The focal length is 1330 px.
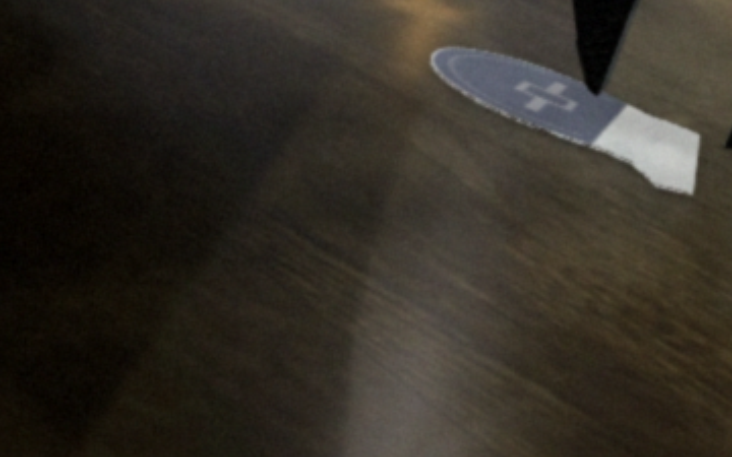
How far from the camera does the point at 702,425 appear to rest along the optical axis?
345 mm

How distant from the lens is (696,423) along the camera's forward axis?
0.345 meters

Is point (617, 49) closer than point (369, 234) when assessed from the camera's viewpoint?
No

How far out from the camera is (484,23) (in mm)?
701

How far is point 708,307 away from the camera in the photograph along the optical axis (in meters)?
0.423

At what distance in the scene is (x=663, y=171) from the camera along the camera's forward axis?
1.774 ft

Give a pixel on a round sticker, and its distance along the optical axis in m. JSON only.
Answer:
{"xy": [484, 72], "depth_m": 0.597}

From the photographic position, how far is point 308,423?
286 mm

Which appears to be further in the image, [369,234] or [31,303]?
[369,234]

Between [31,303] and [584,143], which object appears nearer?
[31,303]

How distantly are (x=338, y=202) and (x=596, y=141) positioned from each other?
180mm

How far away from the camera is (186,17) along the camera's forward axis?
0.537 meters

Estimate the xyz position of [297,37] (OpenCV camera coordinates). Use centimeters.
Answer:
(-2.9, -8.1, 56.1)

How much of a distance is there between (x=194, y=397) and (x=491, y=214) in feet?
0.590

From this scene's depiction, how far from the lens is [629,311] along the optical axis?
1.311ft

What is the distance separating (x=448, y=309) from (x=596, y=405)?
0.049 metres

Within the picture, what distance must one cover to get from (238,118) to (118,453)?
20.7 centimetres

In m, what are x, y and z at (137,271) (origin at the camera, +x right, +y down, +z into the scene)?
(-0.056, 0.010, 0.325)
